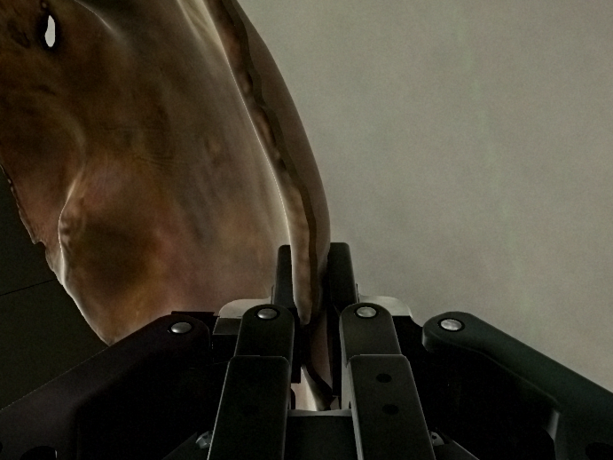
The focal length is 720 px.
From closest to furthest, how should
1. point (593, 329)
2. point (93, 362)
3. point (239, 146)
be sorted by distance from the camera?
point (93, 362)
point (593, 329)
point (239, 146)

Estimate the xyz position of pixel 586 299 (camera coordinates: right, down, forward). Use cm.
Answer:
(8.8, 2.2, 22.5)

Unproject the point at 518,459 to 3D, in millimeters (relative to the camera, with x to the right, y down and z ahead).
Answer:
(42, 46, 144)

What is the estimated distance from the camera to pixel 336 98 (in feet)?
0.977

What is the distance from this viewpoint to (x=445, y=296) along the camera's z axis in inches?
10.89

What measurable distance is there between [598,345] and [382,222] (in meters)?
0.100

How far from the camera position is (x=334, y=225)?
0.323 m

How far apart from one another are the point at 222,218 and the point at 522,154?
0.398ft

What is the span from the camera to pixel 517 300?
0.248 meters

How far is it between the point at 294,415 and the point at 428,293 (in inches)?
6.26

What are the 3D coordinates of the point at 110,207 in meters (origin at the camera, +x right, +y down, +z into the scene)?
(-0.094, -0.011, 0.345)

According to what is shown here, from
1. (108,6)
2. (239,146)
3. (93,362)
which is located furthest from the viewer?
(108,6)

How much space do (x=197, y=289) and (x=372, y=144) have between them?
102 millimetres

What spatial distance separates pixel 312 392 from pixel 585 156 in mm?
106

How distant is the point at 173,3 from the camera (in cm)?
24.3

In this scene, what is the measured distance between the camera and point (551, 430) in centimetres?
13.3

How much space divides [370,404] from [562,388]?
3.8 centimetres

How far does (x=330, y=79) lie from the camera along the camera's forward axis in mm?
298

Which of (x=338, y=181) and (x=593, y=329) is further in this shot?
(x=338, y=181)

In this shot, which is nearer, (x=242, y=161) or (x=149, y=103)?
(x=242, y=161)

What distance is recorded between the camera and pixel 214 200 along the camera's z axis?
0.958 ft

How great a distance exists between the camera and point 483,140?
24.1cm

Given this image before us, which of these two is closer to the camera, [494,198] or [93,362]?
[93,362]
